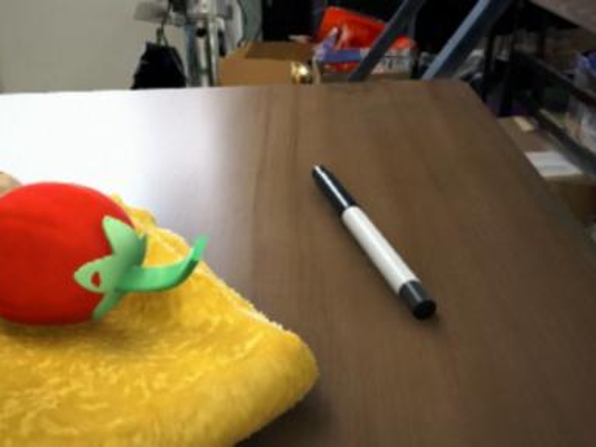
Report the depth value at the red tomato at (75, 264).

195 mm.

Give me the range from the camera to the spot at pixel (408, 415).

214 mm.

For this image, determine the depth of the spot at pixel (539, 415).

213 mm.

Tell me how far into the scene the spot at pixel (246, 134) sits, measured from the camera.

468 mm.

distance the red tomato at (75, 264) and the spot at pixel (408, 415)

116 mm.

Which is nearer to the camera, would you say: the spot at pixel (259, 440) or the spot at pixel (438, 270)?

The spot at pixel (259, 440).

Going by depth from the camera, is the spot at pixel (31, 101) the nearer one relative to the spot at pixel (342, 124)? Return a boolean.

False

